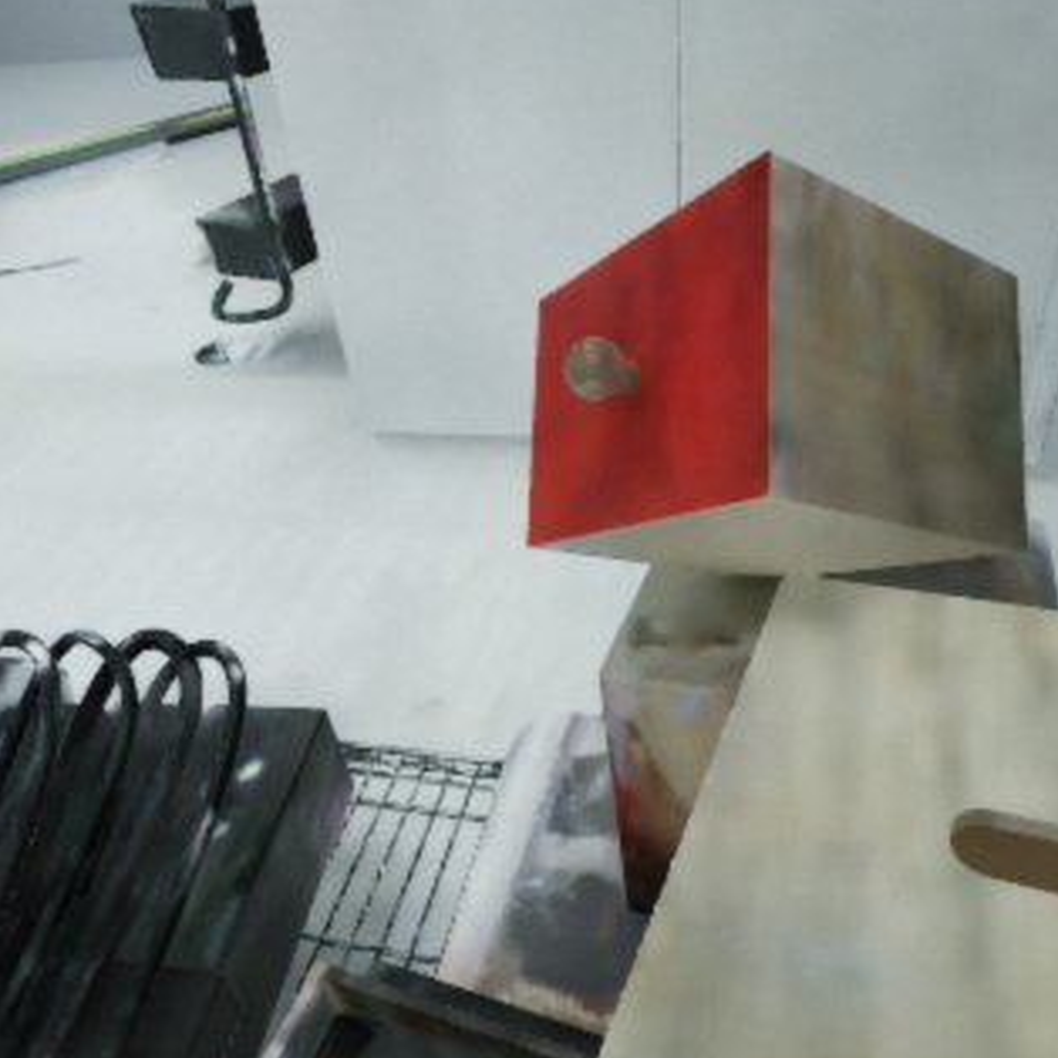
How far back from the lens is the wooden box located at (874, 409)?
24 cm from the camera.
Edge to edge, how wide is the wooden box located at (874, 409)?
I'd put it at 16 cm.
